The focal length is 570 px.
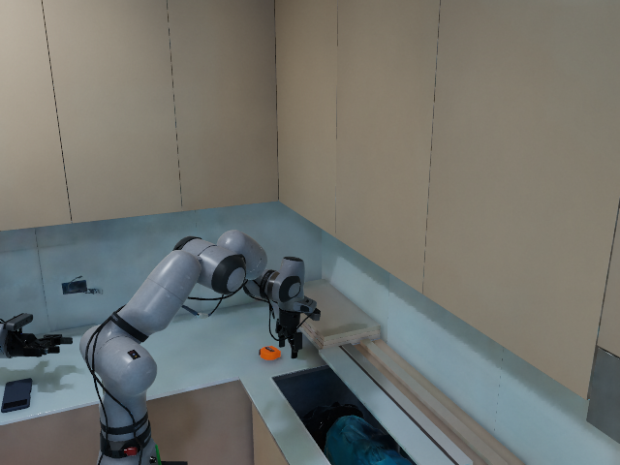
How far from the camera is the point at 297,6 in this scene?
175.8 centimetres

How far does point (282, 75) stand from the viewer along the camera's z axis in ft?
6.39

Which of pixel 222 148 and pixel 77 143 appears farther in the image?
pixel 222 148

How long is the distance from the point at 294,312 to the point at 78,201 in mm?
796

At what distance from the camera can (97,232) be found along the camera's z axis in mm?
2221

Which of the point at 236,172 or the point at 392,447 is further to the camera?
the point at 236,172

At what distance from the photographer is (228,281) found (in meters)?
1.44

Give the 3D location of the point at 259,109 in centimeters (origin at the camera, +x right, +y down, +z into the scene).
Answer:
(-18.0, -43.4, 201.4)

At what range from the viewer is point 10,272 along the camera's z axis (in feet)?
7.01

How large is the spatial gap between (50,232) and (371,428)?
1375mm

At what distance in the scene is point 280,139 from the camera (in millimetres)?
2043

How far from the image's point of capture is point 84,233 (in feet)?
7.23

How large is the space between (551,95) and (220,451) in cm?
172.4

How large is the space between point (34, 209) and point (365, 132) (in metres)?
1.09

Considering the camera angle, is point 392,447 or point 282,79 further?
point 282,79

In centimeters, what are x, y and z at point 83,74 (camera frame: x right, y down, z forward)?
(-70.0, -49.0, 176.1)

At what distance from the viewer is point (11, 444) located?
1.74 m
